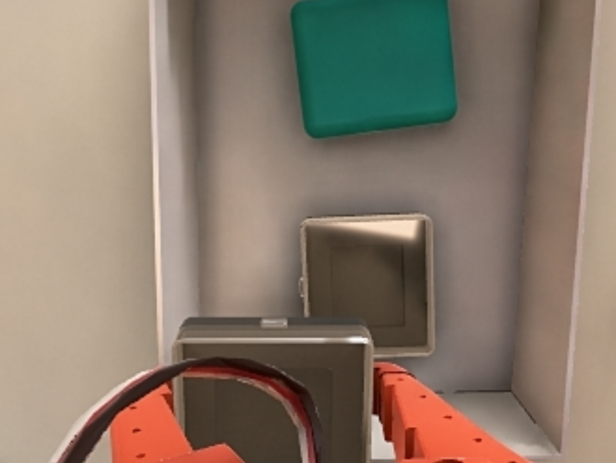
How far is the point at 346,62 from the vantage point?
0.20m

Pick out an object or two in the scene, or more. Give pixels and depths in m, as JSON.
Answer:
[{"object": "green block", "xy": [389, 68], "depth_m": 0.201}, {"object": "small black case", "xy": [355, 277], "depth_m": 0.207}]

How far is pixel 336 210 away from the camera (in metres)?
0.22

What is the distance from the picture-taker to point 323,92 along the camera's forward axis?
202 millimetres

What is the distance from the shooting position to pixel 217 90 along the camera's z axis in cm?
21.9

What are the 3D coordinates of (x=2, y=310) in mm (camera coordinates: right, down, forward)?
(-108, 28, 232)

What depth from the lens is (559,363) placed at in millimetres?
182

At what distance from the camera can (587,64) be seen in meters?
0.17

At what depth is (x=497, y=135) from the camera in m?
0.22

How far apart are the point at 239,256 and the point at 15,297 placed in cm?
8.1

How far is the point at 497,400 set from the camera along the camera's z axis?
0.22 metres

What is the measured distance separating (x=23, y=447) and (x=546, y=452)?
0.18 meters

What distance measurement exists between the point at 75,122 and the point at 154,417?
12.8 centimetres

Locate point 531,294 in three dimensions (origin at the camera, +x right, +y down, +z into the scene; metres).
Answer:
(0.071, 0.020, 0.209)
